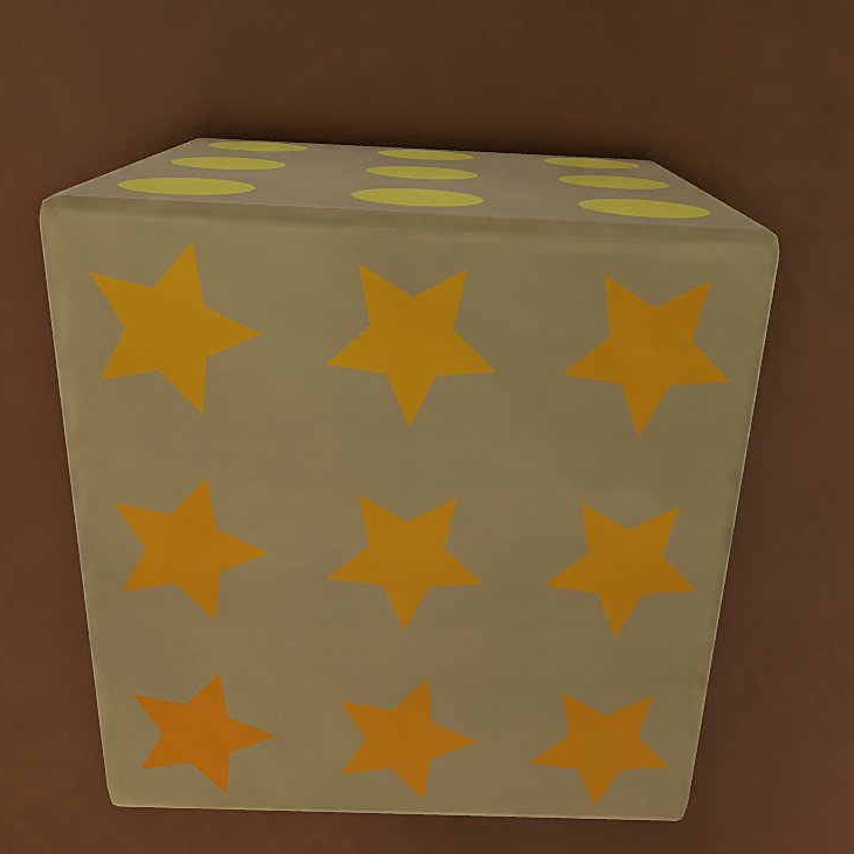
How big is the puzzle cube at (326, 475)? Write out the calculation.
Actual span ≈ 5.2 cm
Edge pixels: (69, 469), (740, 487)
Apparent span = √((740 - 69)² + (487 - 469)²) = 671 px
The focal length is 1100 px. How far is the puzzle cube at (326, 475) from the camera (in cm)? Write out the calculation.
Depth = focal length · actual span / apparent span = 1100 · 5.2 / 671 = 8.5 cm
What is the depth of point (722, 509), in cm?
8.7
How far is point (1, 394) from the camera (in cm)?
13.6
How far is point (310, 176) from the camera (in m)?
0.09
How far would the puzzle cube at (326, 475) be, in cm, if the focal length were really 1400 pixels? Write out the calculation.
Depth = focal length · actual span / apparent span = 1400 · 5.2 / 671 = 10.8 cm
